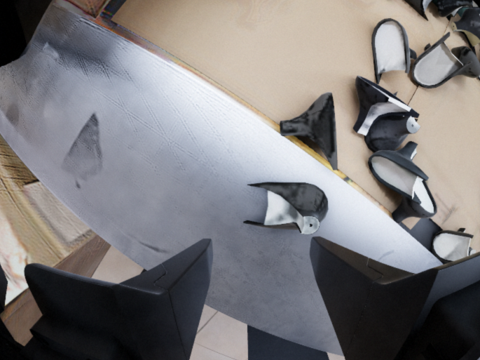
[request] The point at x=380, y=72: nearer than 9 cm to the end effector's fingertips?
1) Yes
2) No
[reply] 2) No
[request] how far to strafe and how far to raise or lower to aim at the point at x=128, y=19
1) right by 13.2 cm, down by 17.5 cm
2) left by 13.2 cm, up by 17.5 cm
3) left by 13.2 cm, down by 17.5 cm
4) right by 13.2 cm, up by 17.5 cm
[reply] 2) left by 13.2 cm, up by 17.5 cm
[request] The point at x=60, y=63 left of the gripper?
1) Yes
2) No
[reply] 1) Yes
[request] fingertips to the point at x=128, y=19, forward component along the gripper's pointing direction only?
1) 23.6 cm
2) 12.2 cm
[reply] 2) 12.2 cm
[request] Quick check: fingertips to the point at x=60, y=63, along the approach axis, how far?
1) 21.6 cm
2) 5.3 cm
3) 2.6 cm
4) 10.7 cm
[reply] 4) 10.7 cm
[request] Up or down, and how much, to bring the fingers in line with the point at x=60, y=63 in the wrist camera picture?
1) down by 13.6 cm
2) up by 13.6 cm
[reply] 2) up by 13.6 cm
